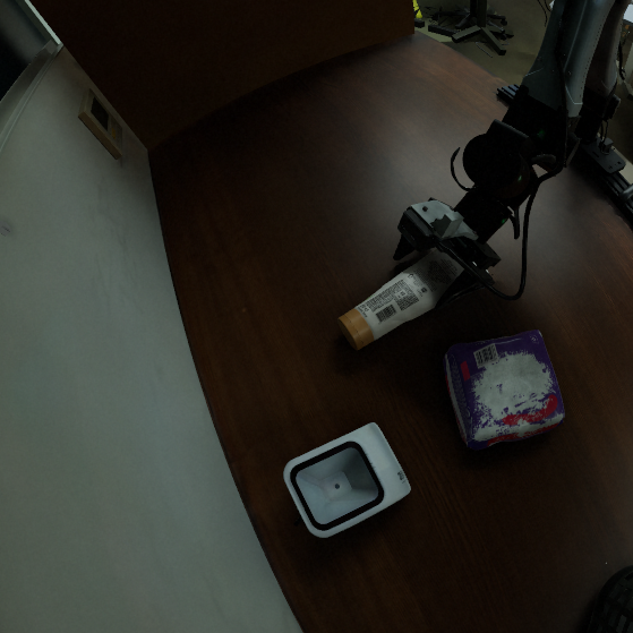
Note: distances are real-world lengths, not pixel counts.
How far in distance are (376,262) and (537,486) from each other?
1.206ft

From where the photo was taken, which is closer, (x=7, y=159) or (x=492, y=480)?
(x=7, y=159)

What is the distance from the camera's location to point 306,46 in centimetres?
69.0

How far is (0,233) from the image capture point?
20.3cm

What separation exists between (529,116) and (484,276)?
191 mm

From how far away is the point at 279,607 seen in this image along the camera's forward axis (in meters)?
0.316

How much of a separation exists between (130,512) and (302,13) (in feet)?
3.087

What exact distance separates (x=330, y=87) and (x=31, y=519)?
2.828ft

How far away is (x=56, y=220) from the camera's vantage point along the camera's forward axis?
0.292m

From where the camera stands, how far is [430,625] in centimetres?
29.2

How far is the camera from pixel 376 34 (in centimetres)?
71.3

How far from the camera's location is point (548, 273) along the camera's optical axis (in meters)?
0.425

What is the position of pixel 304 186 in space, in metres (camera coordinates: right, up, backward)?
(-0.021, 0.222, -0.574)

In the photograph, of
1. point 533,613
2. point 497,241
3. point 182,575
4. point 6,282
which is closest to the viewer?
point 6,282

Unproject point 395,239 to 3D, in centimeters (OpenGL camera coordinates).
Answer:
(11.5, 11.2, -49.6)

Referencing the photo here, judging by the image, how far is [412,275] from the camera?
0.436 m

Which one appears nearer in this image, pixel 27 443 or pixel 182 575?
pixel 27 443
